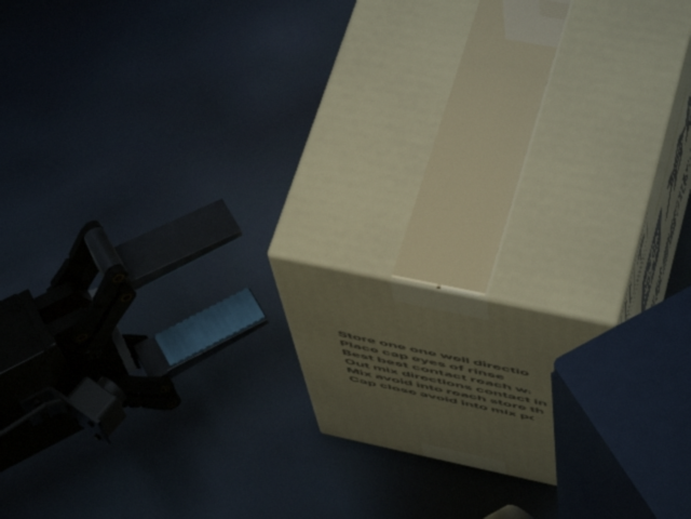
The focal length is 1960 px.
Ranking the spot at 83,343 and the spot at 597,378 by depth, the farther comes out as the spot at 83,343.
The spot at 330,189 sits 100.6 cm from the camera.
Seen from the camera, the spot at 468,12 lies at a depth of 105.3 cm.
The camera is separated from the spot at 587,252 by 97.1 cm.
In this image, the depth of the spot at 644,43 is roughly 102.9 cm.
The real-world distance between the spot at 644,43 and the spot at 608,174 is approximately 8.3 cm.
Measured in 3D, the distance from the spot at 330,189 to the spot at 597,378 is 41.9 cm.
